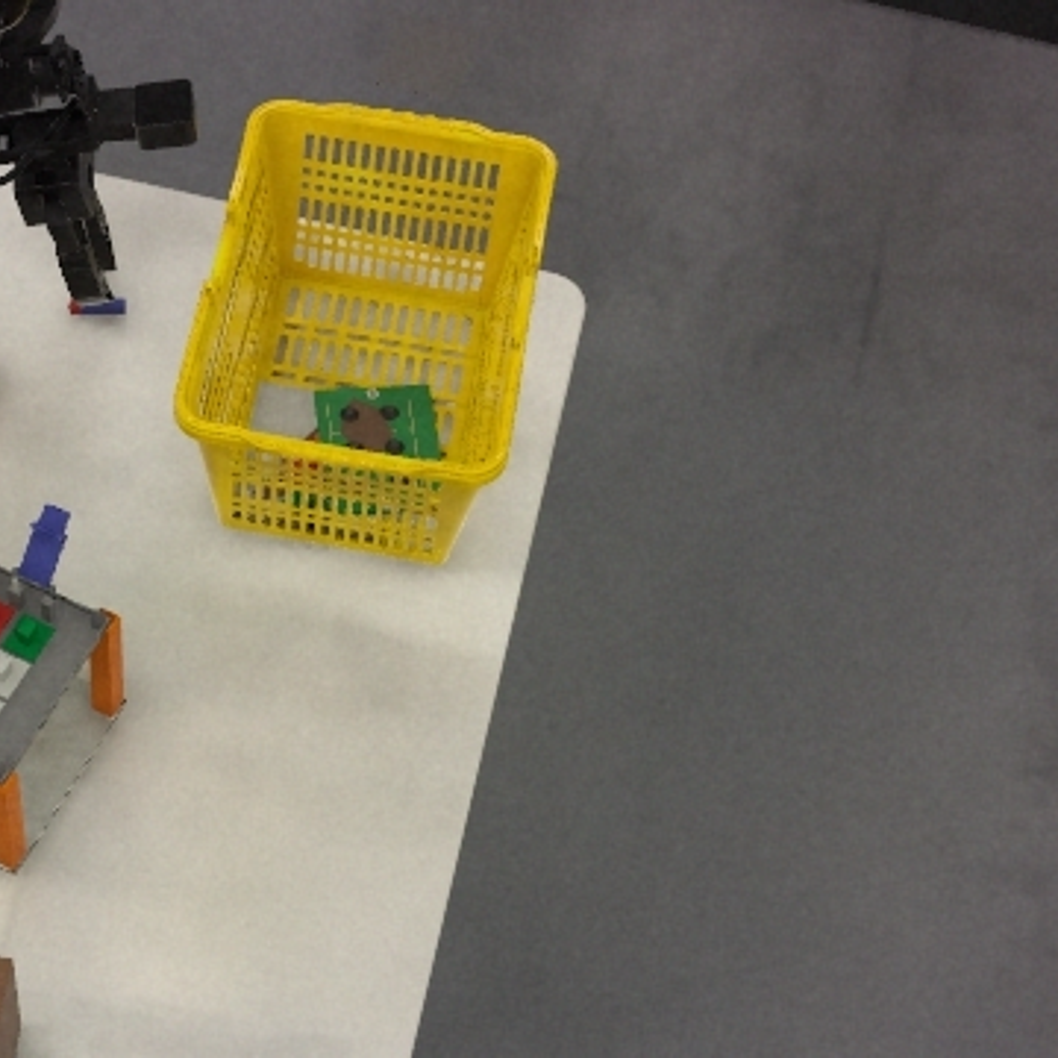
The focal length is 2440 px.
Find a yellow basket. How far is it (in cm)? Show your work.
Location: (277, 204)
Endpoints: (200, 298), (522, 356)
Apparent size = √((522 − 200)² + (356 − 298)²) = 327 px
Real size ≈ 25.5 cm
Depth = focal length × real size ÷ apparent size = 2440 × 25.5 ÷ 327 = 190.3 cm
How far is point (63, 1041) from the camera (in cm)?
176.5
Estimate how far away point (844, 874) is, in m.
2.616
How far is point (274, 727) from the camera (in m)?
1.916
